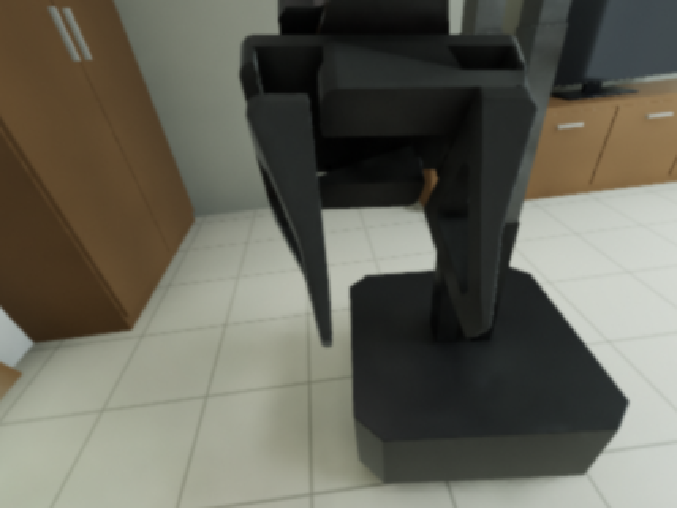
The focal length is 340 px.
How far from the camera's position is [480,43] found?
12.6 centimetres

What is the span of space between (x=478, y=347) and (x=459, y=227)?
82.3 cm

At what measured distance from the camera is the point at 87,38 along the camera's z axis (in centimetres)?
150.1

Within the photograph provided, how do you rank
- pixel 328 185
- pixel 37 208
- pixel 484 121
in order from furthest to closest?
pixel 37 208 > pixel 328 185 > pixel 484 121

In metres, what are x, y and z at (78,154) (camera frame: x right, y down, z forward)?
(-0.944, -0.346, 1.303)

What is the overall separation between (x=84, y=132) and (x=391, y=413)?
149.9 centimetres

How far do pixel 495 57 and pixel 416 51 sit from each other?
3.1 cm

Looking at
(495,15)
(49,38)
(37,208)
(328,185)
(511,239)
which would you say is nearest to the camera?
(328,185)

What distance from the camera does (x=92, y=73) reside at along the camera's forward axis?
1487 millimetres

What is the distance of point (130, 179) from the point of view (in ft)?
5.309

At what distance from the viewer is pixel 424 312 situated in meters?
0.993

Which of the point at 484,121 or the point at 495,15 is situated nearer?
the point at 484,121

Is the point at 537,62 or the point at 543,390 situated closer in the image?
the point at 537,62

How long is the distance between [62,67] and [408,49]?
5.464 feet

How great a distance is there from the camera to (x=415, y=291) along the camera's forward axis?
3.545ft

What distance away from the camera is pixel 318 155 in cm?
17.0

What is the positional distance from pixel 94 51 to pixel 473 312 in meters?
1.957

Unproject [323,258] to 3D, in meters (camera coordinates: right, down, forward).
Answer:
(-0.004, 0.003, 0.105)

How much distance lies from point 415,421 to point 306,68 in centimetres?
74.5

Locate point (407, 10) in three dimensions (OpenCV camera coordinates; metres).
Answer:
(0.024, -0.079, 0.120)

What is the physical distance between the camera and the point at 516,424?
670 millimetres

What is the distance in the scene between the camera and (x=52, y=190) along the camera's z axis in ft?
3.761

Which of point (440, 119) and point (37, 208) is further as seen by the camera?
point (37, 208)
